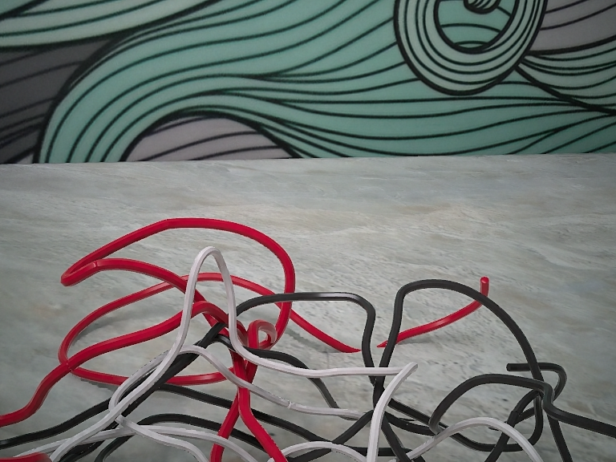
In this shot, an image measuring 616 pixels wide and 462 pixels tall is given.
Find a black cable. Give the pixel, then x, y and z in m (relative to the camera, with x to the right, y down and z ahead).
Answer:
(560, 415), at (0.049, 0.036, 0.216)

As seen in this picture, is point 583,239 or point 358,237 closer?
point 358,237

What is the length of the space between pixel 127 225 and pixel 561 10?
0.40 metres

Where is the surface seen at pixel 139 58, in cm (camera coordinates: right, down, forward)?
(-9.5, -9.8, 62.9)

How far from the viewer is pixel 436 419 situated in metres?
0.24

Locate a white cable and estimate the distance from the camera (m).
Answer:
(168,356), 0.246 m

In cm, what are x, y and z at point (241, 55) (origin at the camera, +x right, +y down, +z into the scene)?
(-3.9, -10.3, 65.5)

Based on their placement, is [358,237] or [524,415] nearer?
[524,415]

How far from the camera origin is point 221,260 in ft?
0.82

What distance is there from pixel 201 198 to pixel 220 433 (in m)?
0.27

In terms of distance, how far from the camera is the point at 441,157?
65.5 centimetres

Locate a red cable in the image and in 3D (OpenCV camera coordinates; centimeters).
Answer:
[64, 356], at (-7.2, 3.7, 33.2)

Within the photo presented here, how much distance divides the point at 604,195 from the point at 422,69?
164 millimetres

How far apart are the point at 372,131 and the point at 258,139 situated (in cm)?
7.9

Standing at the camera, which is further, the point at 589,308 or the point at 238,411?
the point at 589,308

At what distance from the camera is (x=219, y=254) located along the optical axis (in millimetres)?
249

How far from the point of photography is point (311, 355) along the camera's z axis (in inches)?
13.95

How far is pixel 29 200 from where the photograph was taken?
49.1 cm

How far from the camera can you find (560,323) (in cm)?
40.4

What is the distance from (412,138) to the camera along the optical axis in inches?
28.51
